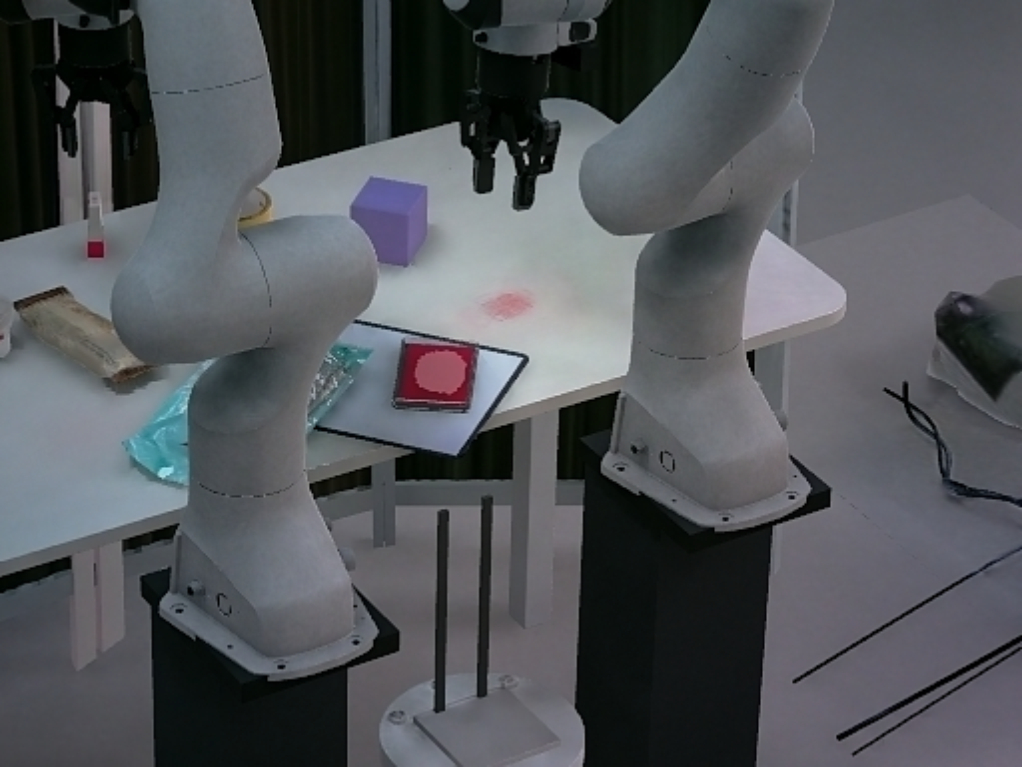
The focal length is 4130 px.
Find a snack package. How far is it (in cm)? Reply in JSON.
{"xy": [50, 306], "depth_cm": 436.4}
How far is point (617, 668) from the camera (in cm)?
428.3
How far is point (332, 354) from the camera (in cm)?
430.4
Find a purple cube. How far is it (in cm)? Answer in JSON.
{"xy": [404, 224], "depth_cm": 448.8}
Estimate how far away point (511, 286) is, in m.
4.49
